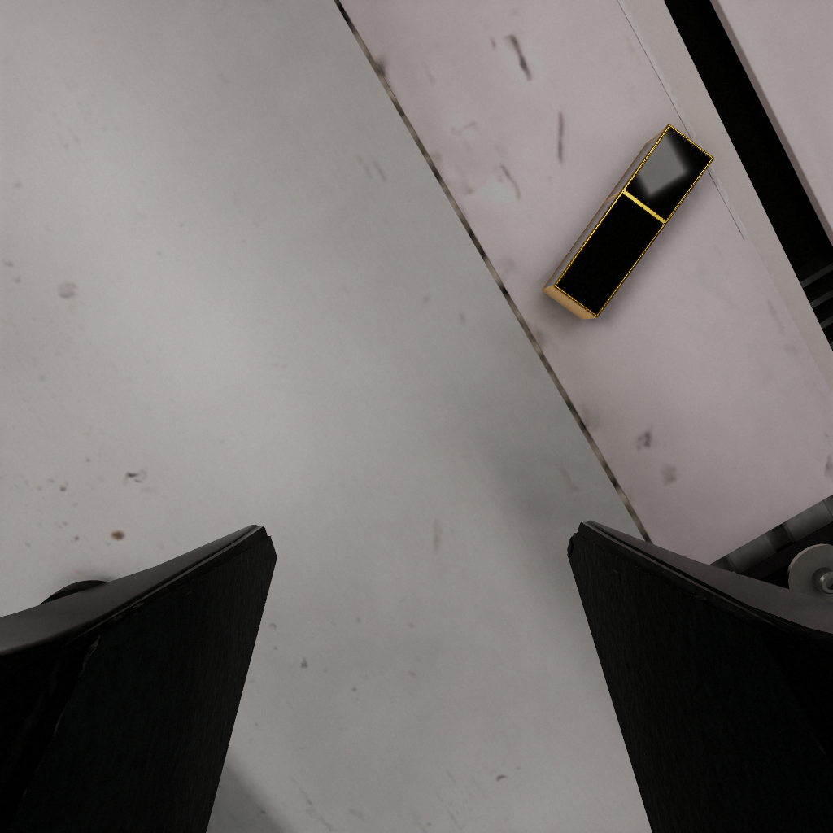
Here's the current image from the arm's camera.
Distance the end effector must still advance to draw even with the point at [795, 441] in mm? Format: JSON Answer: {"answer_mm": 110}
Estimate how much forward motion is left before the fingertips come level with the point at [215, 332]. [mm] Format: JSON Answer: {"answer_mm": 140}
Give me the range from the camera to the point at [712, 528]. [mm] Format: JSON Answer: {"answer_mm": 260}
does the tool need to go right to center on the point at [215, 332]
Format: JSON Answer: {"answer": false}
right shift needed to reach the point at [795, 441]? Format: JSON Answer: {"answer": true}
Is the point at [712, 528] further left than the gripper is? Format: JSON Answer: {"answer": false}
